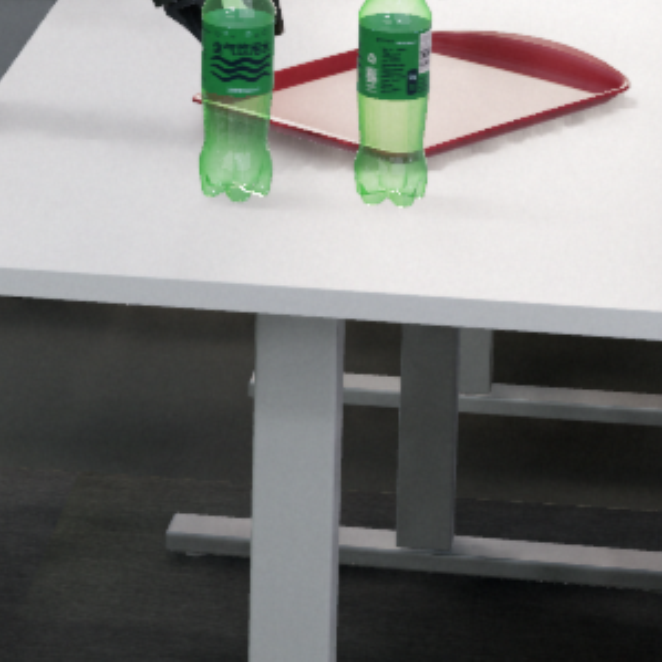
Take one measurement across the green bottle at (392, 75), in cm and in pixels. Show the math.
True size ≈ 6.2 cm
Edges: (356, 74), (429, 76)
Size in pixels = √((429 − 356)² + (76 − 74)²) = 73 px
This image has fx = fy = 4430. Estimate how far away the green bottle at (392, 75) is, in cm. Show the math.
Distance from the camera = focal length × true size ÷ size in pixels = 4430 × 6.2 ÷ 73 = 376.2 cm
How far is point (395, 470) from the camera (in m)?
5.269
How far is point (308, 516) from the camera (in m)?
3.736
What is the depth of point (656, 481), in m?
5.238
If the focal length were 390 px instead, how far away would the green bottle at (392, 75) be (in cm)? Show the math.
Distance from the camera = focal length × true size ÷ size in pixels = 390 × 6.2 ÷ 73 = 33.1 cm
